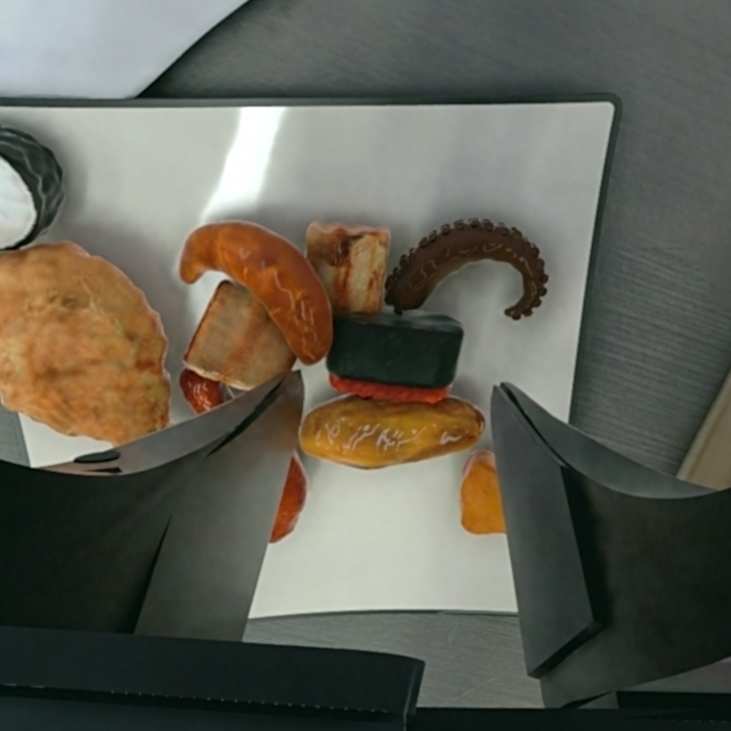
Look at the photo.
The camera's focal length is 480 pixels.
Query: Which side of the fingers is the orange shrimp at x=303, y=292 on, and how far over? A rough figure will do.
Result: 3cm left.
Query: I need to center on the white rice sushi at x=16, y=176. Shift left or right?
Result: Left!
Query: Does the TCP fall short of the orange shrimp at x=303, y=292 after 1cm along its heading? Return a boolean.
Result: True
